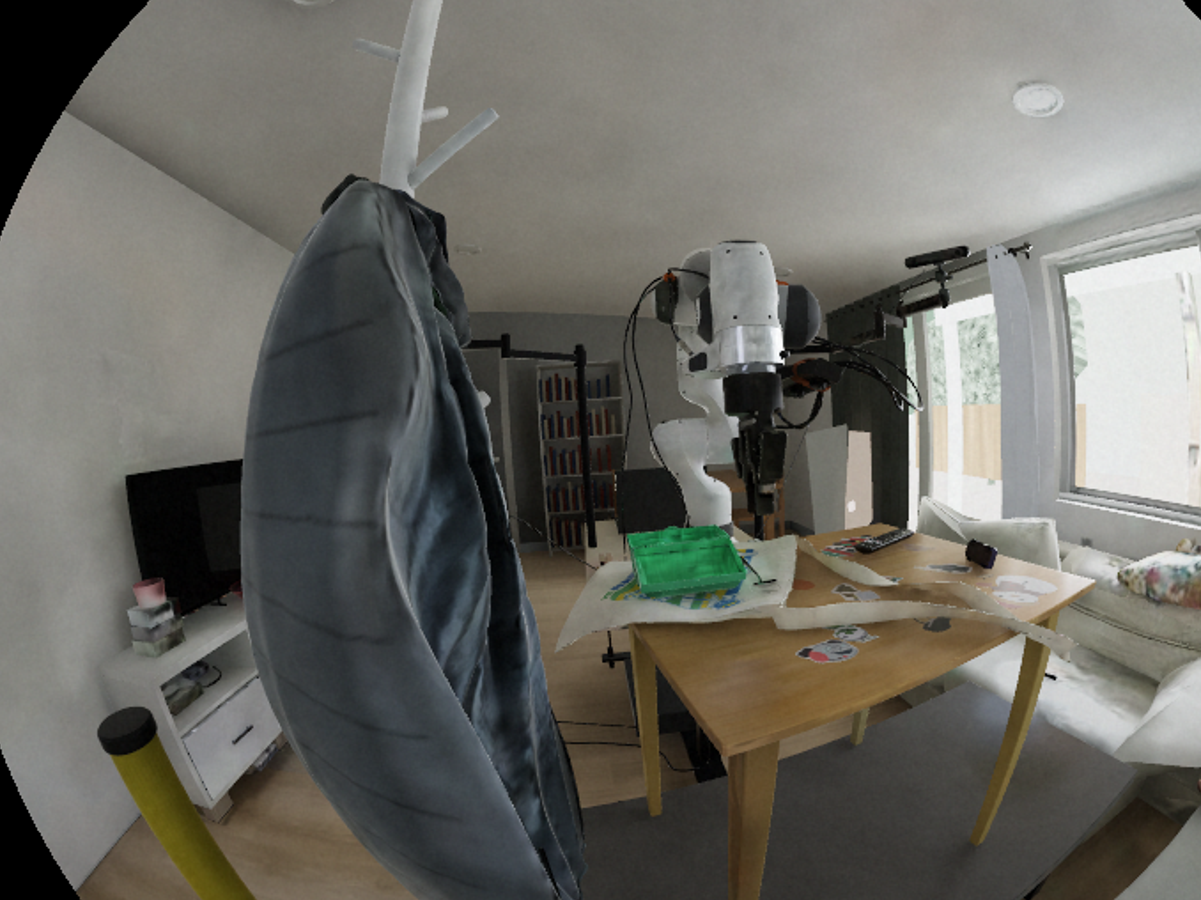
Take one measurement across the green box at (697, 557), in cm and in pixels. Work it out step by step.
Actual size ≈ 14.4 cm
Opposite edges: (632, 566), (736, 552)
Size in the image = √((736 − 632)² + (566 − 552)²) = 105 px
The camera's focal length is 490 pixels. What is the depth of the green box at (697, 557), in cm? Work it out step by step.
Depth = focal length × actual size / size in the image = 490 × 14.4 / 105 = 67.2 cm
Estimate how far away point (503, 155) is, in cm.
161.6
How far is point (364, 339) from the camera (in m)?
0.251
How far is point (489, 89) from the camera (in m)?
1.165
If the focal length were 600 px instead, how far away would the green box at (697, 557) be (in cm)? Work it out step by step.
Depth = focal length × actual size / size in the image = 600 × 14.4 / 105 = 82.3 cm
